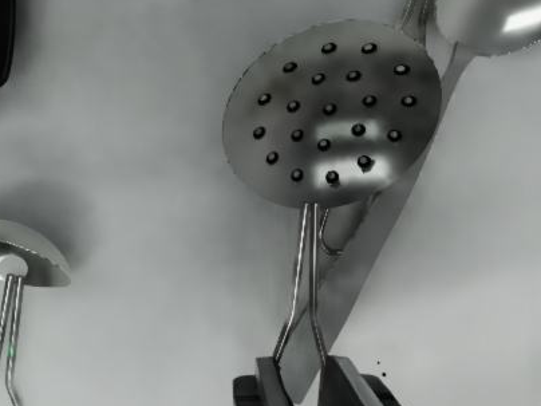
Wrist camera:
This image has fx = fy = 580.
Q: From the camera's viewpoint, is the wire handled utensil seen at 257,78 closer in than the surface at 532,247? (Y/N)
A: Y
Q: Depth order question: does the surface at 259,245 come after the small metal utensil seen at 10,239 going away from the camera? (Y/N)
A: Y
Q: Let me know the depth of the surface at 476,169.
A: 19.8 cm
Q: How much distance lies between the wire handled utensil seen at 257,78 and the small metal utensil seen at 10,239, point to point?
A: 7.5 cm
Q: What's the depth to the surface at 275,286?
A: 19.3 cm
